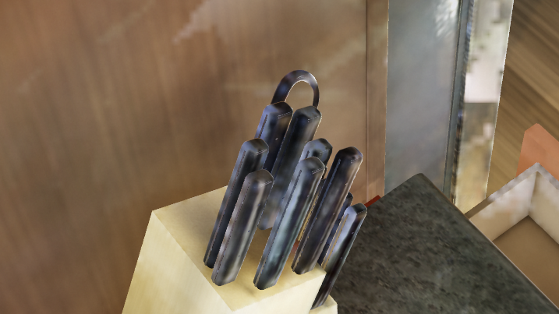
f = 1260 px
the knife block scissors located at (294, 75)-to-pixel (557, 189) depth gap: 38.1 centimetres
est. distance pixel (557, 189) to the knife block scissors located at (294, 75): 48.0 centimetres
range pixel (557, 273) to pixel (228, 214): 57.7 centimetres
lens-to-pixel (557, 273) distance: 135.1 centimetres
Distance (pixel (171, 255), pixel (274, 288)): 8.3 centimetres
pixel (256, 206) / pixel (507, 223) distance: 57.3 centimetres
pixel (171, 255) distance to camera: 94.7 centimetres
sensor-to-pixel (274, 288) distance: 92.7 centimetres
